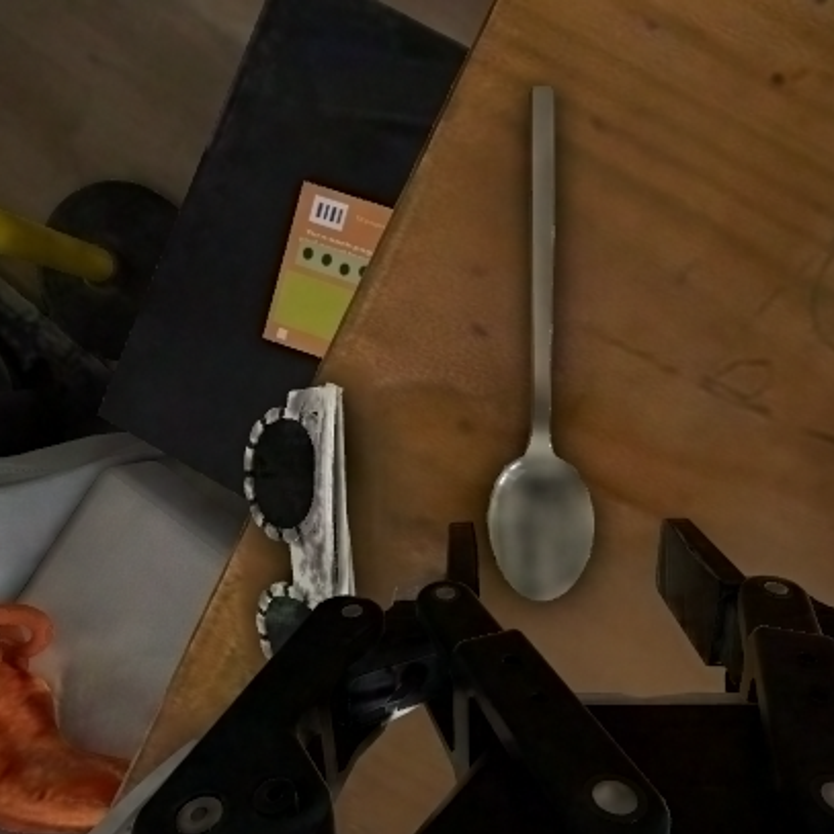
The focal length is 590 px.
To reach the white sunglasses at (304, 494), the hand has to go left.
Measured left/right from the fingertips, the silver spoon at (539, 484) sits 0.001 meters left.
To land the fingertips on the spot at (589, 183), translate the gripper 0.011 meters right, 0.099 meters up and 0.063 meters forward.
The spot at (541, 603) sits 0.053 meters from the gripper's fingertips.
